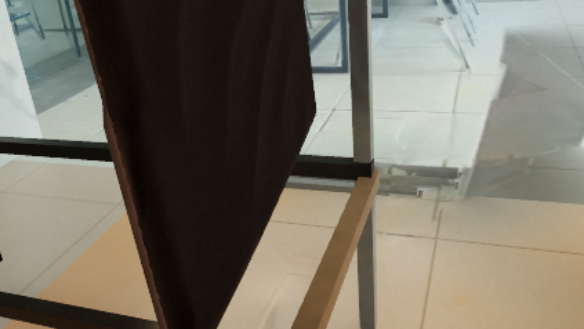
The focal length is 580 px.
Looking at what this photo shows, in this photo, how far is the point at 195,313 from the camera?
248mm

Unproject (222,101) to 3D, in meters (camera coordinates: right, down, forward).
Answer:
(-0.034, -0.031, 0.279)

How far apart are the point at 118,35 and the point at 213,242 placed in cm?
11.0

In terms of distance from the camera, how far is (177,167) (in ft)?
0.771

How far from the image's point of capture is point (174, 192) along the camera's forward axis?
23.2 cm

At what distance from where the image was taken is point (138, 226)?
219 millimetres

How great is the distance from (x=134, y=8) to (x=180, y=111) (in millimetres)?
48

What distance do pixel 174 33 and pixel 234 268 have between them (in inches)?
4.84

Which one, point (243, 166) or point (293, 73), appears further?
point (293, 73)

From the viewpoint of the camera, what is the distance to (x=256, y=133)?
328 millimetres

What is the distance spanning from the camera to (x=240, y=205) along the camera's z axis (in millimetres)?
303

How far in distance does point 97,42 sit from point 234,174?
0.384 ft

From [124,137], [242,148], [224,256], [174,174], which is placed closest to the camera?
[124,137]

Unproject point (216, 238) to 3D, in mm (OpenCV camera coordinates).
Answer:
(-36, 35, 270)

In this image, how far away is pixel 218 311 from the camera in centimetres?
27.2

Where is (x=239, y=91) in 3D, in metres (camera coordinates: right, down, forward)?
(-0.027, -0.038, 0.301)

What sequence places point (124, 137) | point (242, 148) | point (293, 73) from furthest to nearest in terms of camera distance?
1. point (293, 73)
2. point (242, 148)
3. point (124, 137)

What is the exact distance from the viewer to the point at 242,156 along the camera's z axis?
306 mm

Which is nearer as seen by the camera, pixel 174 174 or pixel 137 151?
pixel 137 151

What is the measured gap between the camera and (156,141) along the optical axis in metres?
0.220

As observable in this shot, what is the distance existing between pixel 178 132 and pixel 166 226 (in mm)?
39

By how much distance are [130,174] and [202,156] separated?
0.051 m

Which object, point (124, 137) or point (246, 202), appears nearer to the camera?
point (124, 137)
